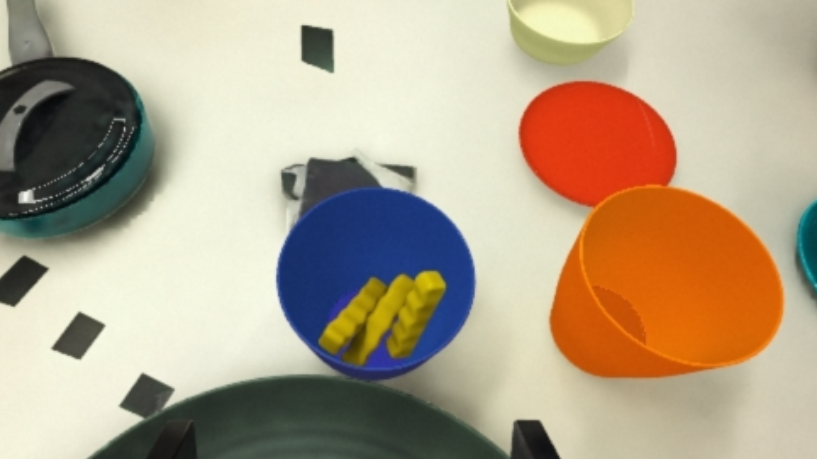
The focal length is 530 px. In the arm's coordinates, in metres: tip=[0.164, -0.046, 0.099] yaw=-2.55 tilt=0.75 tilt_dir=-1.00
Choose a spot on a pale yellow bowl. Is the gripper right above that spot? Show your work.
Pale yellow bowl: at (572, 2)
Going straight down, the gripper lands at: (354, 453)
Offset right in the image ≈ 0.153 m
Offset up in the image ≈ 0.301 m
Image right, in the arm's axes = (cos(yaw), sin(yaw)) = (cos(-2.55), sin(-2.55)) = (-0.830, -0.558)
Image up, in the arm's axes = (-sin(yaw), cos(yaw)) = (0.558, -0.830)
Move = offset right × image right + offset up × image up = 0.153 × (-0.830, -0.558) + 0.301 × (0.558, -0.830) = (0.041, -0.335) m
New position = tip + move = (0.164, -0.046) + (0.041, -0.335) = (0.205, -0.381) m
Distance to move = √(0.041² + (-0.335)²) = 0.337 m
Lined up (within 0.02 m)? 0.337 ≥ 0.02, so no
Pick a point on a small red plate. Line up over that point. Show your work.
Small red plate: at (575, 149)
Going straight down, the gripper lands at: (354, 453)
Offset right in the image ≈ 0.135 m
Offset up in the image ≈ 0.176 m
Image right, in the arm's axes = (cos(yaw), sin(yaw)) = (cos(-2.55), sin(-2.55)) = (-0.830, -0.558)
Image up, in the arm's axes = (-sin(yaw), cos(yaw)) = (0.558, -0.830)
Move = offset right × image right + offset up × image up = 0.135 × (-0.830, -0.558) + 0.176 × (0.558, -0.830) = (-0.014, -0.221) m
New position = tip + move = (0.164, -0.046) + (-0.014, -0.221) = (0.150, -0.267) m
Distance to move = √((-0.014)² + (-0.221)²) = 0.221 m
Lined up already (within 0.02 m)? 0.221 ≥ 0.02, so no
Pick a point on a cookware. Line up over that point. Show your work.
Cookware: at (50, 139)
Going straight down, the gripper lands at: (354, 453)
Offset right in the image ≈ -0.166 m
Offset up in the image ≈ 0.153 m
Image right, in the arm's axes = (cos(yaw), sin(yaw)) = (cos(-2.55), sin(-2.55)) = (-0.830, -0.558)
Image up, in the arm's axes = (-sin(yaw), cos(yaw)) = (0.558, -0.830)
Move = offset right × image right + offset up × image up = -0.166 × (-0.830, -0.558) + 0.153 × (0.558, -0.830) = (0.223, -0.034) m
New position = tip + move = (0.164, -0.046) + (0.223, -0.034) = (0.387, -0.080) m
Distance to move = √(0.223² + (-0.034)²) = 0.226 m
Lined up already (within 0.02 m)? 0.226 ≥ 0.02, so no
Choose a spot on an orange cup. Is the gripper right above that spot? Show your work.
Orange cup: at (700, 307)
Going straight down, the gripper lands at: (354, 453)
Offset right in the image ≈ 0.160 m
Offset up in the image ≈ 0.061 m
Image right, in the arm's axes = (cos(yaw), sin(yaw)) = (cos(-2.55), sin(-2.55)) = (-0.830, -0.558)
Image up, in the arm's axes = (-sin(yaw), cos(yaw)) = (0.558, -0.830)
Move = offset right × image right + offset up × image up = 0.160 × (-0.830, -0.558) + 0.061 × (0.558, -0.830) = (-0.099, -0.140) m
New position = tip + move = (0.164, -0.046) + (-0.099, -0.140) = (0.065, -0.186) m
Distance to move = √((-0.099)² + (-0.140)²) = 0.171 m
Lined up (within 0.02 m)? 0.171 ≥ 0.02, so no
